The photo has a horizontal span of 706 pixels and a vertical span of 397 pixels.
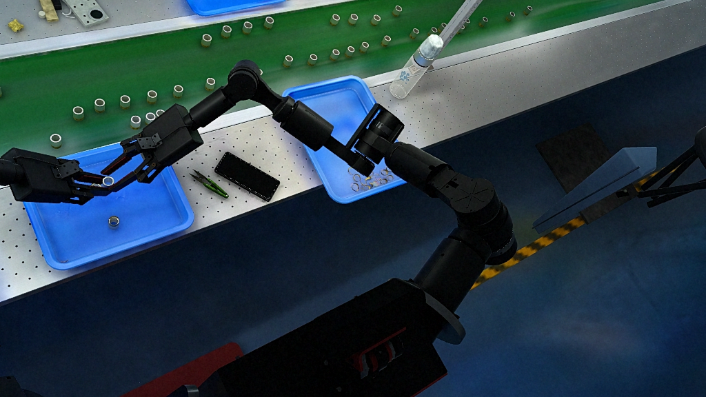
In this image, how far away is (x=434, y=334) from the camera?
0.98 meters

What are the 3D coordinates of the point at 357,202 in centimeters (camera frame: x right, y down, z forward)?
(2.0, 2.0, 249.2)

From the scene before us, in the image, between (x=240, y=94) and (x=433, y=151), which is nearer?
(x=240, y=94)

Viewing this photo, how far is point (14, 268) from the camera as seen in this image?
121.4 cm

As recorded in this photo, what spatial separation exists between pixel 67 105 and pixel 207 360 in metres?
0.96

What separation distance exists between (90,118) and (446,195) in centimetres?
93.0

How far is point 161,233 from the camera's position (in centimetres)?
133.2

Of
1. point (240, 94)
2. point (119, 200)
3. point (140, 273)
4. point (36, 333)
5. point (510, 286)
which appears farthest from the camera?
point (510, 286)

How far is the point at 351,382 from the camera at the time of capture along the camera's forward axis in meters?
0.80

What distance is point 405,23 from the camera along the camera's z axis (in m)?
2.04

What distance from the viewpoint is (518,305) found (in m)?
2.59

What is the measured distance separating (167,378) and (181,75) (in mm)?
982

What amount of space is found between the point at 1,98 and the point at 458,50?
4.753ft

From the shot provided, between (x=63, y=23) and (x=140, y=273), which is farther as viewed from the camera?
(x=140, y=273)

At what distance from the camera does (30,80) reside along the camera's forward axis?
1.42 meters

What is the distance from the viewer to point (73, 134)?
4.581 feet

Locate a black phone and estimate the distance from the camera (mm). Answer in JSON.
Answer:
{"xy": [245, 180], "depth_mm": 1501}

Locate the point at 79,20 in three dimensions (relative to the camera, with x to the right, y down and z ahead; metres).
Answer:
(-0.732, -0.477, 1.528)

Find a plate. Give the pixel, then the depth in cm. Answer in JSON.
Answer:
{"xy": [94, 16], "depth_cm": 153.8}
